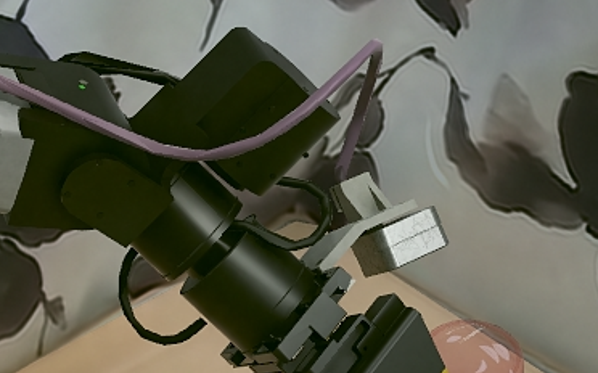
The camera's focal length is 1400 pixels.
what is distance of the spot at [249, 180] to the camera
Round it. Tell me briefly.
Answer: The camera is 0.71 metres from the spot at [249, 180].
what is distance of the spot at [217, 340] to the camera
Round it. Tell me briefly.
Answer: The camera is 1.09 metres from the spot at [217, 340].
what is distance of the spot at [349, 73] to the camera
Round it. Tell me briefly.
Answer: The camera is 0.63 metres from the spot at [349, 73].
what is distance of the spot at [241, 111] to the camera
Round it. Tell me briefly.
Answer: The camera is 0.70 metres from the spot at [241, 111].
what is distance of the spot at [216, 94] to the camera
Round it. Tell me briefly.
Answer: The camera is 0.69 metres from the spot at [216, 94].
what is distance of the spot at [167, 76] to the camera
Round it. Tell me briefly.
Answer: The camera is 0.74 metres from the spot at [167, 76].
